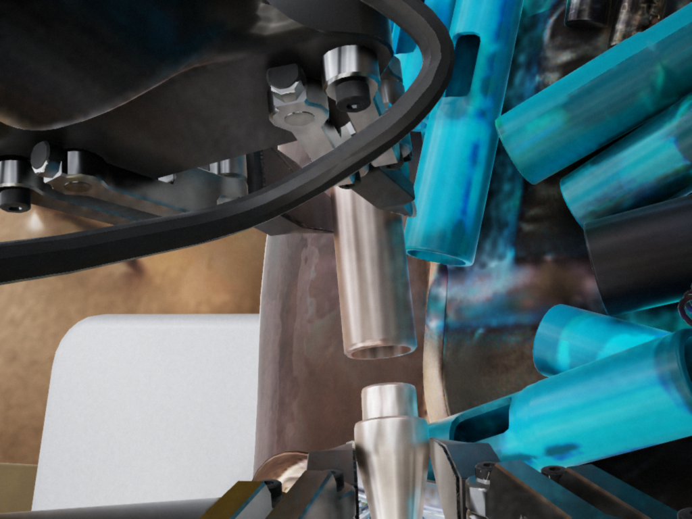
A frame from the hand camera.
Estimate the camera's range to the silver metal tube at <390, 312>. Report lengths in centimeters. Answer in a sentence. The silver metal tube at <390, 312> sits 22.6 cm from the camera.
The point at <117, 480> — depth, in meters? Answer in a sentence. Relative to the camera, the point at <117, 480> sits at a depth of 0.815 m.
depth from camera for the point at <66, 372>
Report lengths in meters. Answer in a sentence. The point at <66, 372> sits 0.875 m from the camera.
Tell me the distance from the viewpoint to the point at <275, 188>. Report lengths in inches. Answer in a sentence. From the viewpoint of this photo, the point at <275, 188> is 4.7 in away.
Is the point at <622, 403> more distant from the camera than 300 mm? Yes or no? No.
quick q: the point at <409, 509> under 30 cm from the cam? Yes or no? Yes.
